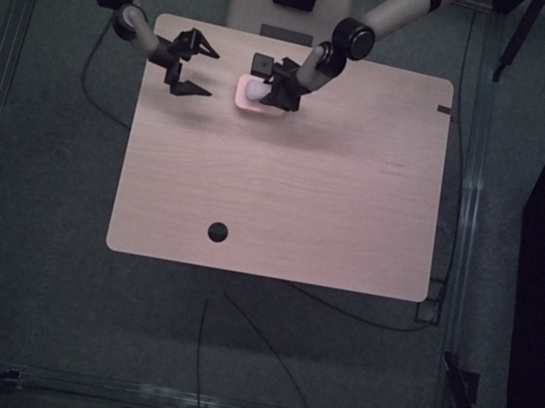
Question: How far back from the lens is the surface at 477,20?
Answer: about 1.72 m

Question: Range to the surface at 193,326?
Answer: about 1.45 m

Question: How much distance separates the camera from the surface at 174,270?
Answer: about 1.46 m

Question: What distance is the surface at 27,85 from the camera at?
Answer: about 1.45 m

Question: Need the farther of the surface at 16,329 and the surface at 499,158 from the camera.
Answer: the surface at 499,158

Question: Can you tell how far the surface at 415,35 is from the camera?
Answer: about 1.68 m

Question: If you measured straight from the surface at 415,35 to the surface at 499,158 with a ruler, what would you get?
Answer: about 0.68 m

